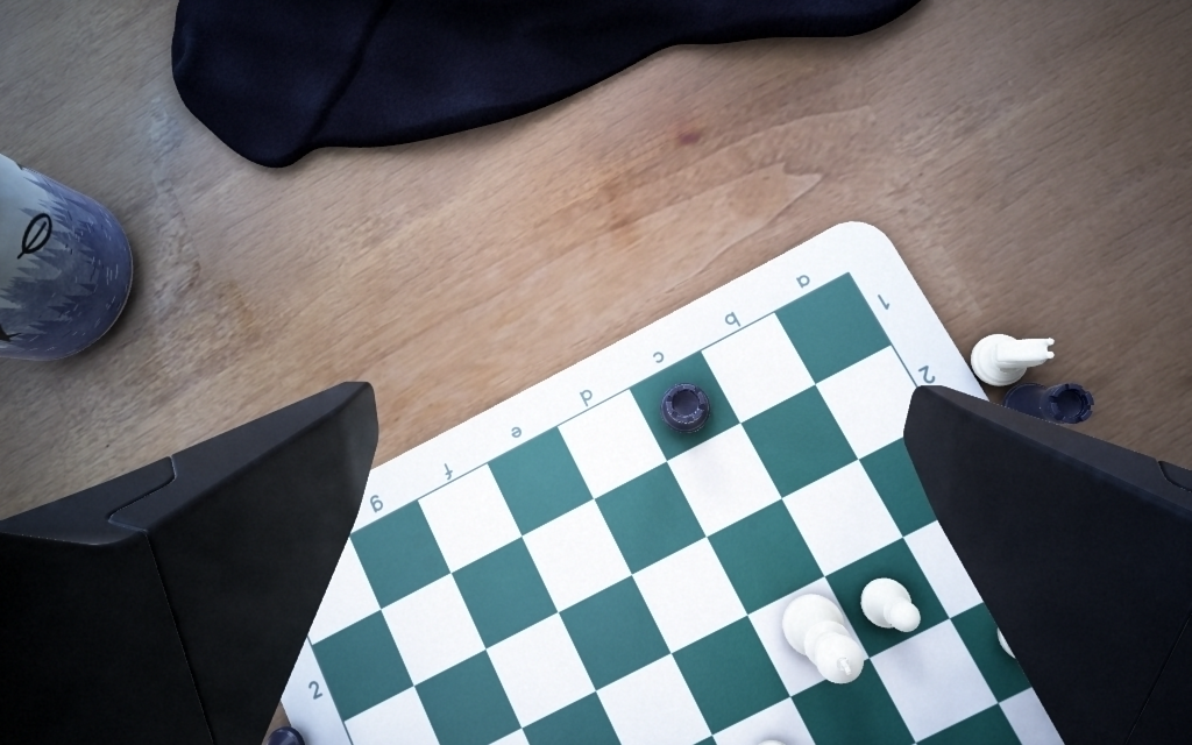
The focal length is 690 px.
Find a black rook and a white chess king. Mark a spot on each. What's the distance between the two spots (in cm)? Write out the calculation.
Black rook: pixel (683, 404), depth ≈ 29.2 cm
White chess king: pixel (816, 633), depth ≈ 27.0 cm
Offset in the image plane ≈ 10.1 cm
Depth offset = 29.2 - 27.0 = 2.2 cm
Total distance = √(offset in the image plane² + depth offset²) = √(10.1² + 2.2²) = 10.3 cm
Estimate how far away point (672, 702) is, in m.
0.31
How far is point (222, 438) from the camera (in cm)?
8.2
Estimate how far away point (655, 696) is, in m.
0.31
